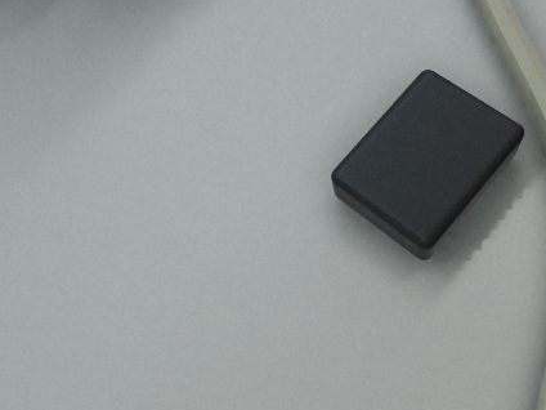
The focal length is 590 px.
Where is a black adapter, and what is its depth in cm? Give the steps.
Location: (425, 164)
Opposite edges: (373, 224), (477, 98)
Span in pixels = √((477 − 373)² + (224 − 98)²) = 163 px
True span ≈ 4.9 cm
Depth = focal length × true span ÷ span in pixels = 590 × 4.9 ÷ 163 = 17.7 cm
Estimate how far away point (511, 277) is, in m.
0.17
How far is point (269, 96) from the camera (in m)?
0.21
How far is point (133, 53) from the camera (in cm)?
22.2
